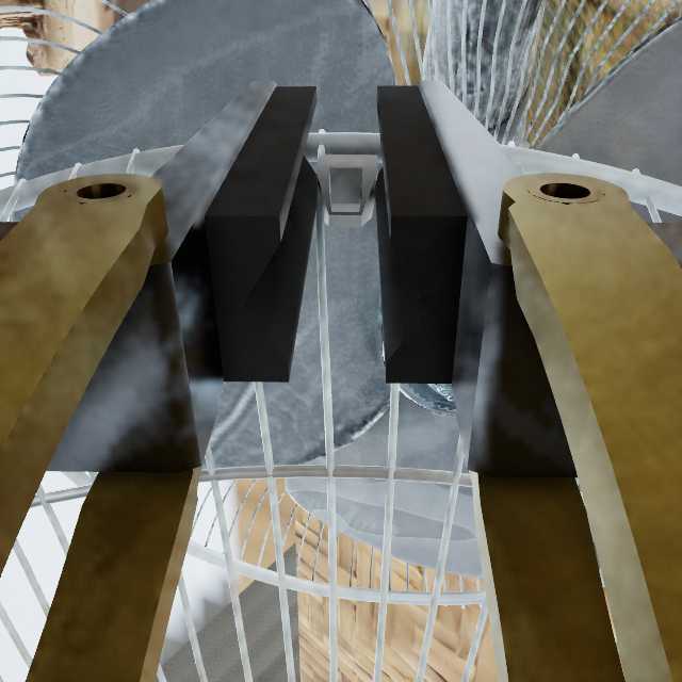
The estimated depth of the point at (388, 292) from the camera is 3.4 in.
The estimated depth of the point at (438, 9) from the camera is 12.4 in.
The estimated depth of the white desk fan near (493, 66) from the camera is 11.6 in.
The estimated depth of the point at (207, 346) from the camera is 2.7 in.
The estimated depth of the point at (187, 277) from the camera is 2.4 in.
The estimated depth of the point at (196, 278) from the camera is 2.5 in.
